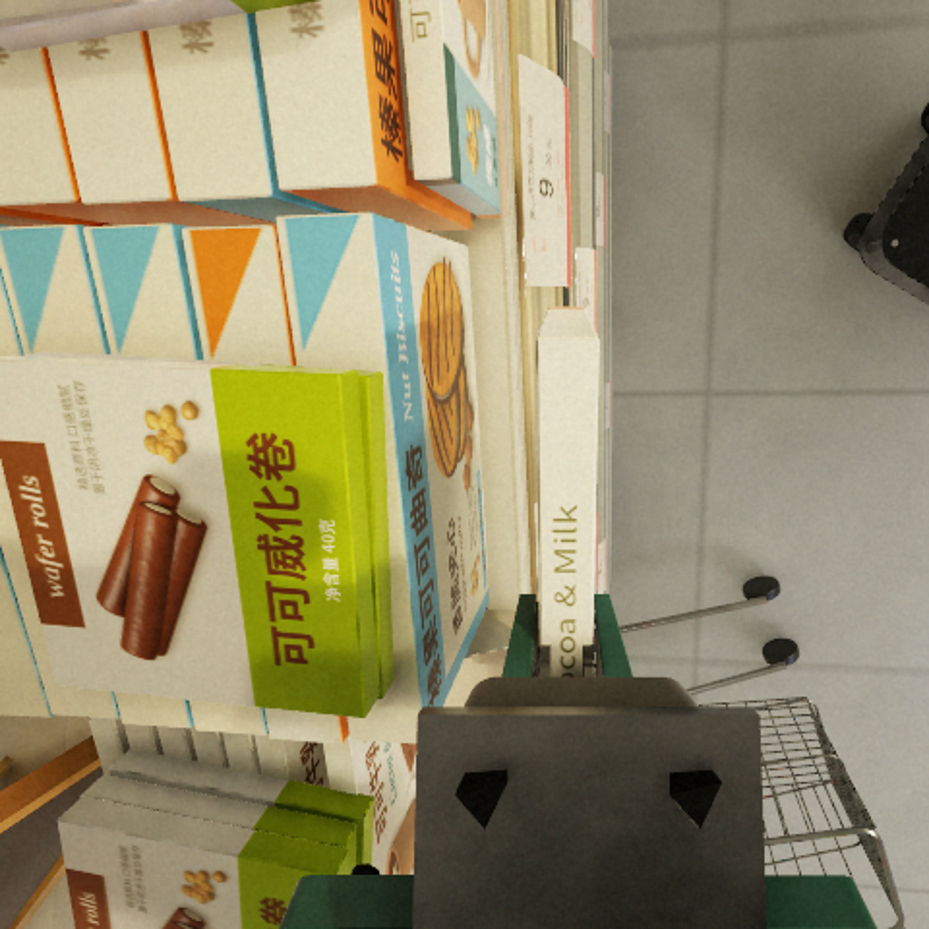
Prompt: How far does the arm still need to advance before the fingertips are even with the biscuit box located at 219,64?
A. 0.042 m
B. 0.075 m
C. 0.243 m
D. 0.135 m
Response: A. 0.042 m

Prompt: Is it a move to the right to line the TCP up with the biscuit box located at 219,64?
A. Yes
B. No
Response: B. No

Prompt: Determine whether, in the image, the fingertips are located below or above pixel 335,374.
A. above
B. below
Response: B. below

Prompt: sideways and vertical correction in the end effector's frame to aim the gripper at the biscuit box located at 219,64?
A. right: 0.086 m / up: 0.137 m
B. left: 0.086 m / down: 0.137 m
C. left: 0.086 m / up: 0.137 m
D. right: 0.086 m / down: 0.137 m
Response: C. left: 0.086 m / up: 0.137 m

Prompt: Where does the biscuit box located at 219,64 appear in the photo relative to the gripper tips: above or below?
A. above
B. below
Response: A. above

